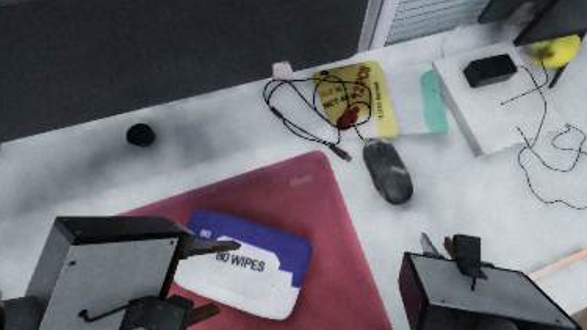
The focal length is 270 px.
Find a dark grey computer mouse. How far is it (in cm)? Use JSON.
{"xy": [385, 179], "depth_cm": 47.3}
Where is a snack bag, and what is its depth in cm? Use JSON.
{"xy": [374, 82], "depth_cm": 55.0}
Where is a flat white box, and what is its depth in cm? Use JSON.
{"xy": [479, 104], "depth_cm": 54.2}
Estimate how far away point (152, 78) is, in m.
0.445
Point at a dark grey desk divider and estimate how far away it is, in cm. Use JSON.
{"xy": [162, 16], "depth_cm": 35.0}
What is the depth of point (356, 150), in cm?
52.2
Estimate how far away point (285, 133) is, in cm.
52.5
